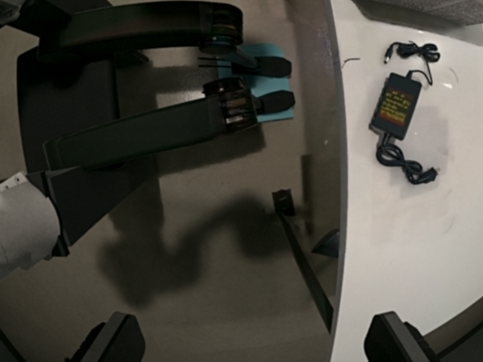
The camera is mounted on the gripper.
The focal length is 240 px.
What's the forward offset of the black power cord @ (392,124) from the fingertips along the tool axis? 23.2 cm
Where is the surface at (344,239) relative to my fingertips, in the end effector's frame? 14.6 cm to the right; 10.6 cm down; 27.3 cm forward
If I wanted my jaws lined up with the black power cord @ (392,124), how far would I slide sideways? 18.8 cm to the right
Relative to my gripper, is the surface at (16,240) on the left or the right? left
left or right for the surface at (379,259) right
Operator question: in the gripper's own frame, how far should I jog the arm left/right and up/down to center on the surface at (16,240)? 36.6 cm to the left; 8.2 cm down
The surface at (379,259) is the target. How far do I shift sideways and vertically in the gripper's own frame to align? 22.6 cm to the right; 15.7 cm down
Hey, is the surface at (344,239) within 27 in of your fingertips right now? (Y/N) Y
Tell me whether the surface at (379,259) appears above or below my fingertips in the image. above
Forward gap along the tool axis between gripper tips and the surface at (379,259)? 27.9 cm
